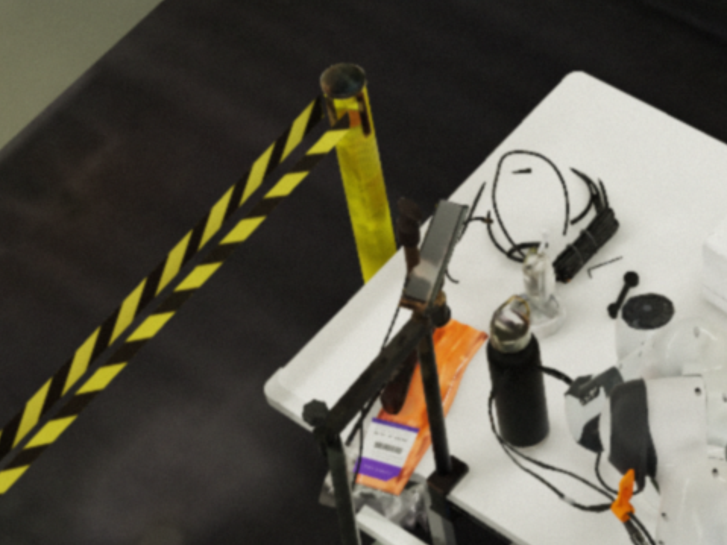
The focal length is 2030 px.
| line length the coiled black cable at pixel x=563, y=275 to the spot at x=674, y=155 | 1 foot |
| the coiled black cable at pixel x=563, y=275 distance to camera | 10 feet |
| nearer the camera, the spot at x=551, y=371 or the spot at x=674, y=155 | the spot at x=551, y=371 |
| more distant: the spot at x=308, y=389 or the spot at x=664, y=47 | the spot at x=664, y=47 |
